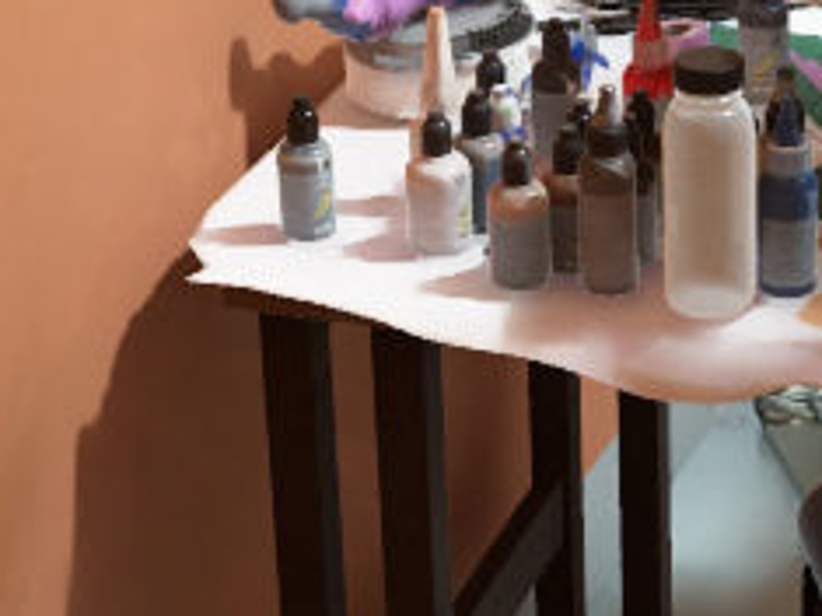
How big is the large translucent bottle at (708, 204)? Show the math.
True size ≈ 12.8 cm
Endpoints: (708, 98), (708, 318)
Size in the image = 318 - 98 = 220 px
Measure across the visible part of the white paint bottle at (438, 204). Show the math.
True size ≈ 6.1 cm
Endpoints: (438, 158), (438, 258)
Size in the image = 258 - 158 = 100 px
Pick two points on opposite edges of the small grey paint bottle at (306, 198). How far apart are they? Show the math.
True size ≈ 6.1 cm
Endpoints: (306, 144), (306, 241)
Size in the image = 241 - 144 = 97 px
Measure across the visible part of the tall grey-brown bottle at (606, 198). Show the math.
True size ≈ 12.6 cm
Endpoints: (606, 84), (606, 297)
Size in the image = 297 - 84 = 213 px
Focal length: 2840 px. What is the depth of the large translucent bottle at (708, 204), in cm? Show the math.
Distance from the camera = focal length × true size / size in the image = 2840 × 12.8 / 220 = 165.2 cm
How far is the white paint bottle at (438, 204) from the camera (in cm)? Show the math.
Distance from the camera = focal length × true size / size in the image = 2840 × 6.1 / 100 = 173.2 cm
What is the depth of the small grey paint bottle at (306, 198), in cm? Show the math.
Distance from the camera = focal length × true size / size in the image = 2840 × 6.1 / 97 = 178.6 cm
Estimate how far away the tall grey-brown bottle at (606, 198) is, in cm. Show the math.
Distance from the camera = focal length × true size / size in the image = 2840 × 12.6 / 213 = 168.0 cm
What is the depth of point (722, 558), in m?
2.682
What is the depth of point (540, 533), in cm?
227.9
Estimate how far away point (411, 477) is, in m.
1.773
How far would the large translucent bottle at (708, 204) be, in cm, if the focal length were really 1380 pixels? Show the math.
Distance from the camera = focal length × true size / size in the image = 1380 × 12.8 / 220 = 80.3 cm
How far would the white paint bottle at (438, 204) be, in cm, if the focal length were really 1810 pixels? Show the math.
Distance from the camera = focal length × true size / size in the image = 1810 × 6.1 / 100 = 110.4 cm
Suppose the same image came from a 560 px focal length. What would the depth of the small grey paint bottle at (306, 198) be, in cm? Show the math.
Distance from the camera = focal length × true size / size in the image = 560 × 6.1 / 97 = 35.2 cm
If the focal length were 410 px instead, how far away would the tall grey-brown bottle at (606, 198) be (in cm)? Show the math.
Distance from the camera = focal length × true size / size in the image = 410 × 12.6 / 213 = 24.3 cm
